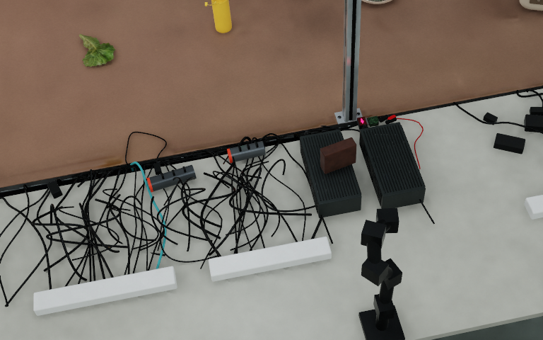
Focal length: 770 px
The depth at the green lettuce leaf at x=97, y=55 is 9.1 feet.
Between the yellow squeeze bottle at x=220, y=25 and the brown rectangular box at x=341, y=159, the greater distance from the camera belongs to the yellow squeeze bottle.
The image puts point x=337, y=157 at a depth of 7.5 feet.
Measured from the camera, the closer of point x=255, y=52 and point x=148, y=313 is point x=148, y=313.
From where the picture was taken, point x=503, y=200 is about 7.6 feet away.
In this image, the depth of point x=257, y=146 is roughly 8.0 feet.
